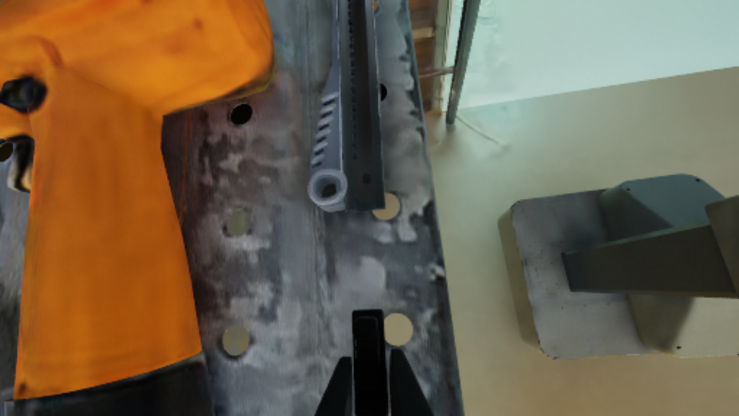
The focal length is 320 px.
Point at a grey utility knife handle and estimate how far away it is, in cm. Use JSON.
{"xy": [335, 98], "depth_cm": 14.1}
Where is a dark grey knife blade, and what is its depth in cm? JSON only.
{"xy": [363, 103], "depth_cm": 13.9}
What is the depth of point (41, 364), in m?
0.092
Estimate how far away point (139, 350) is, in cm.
9.8
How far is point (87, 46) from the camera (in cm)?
11.5
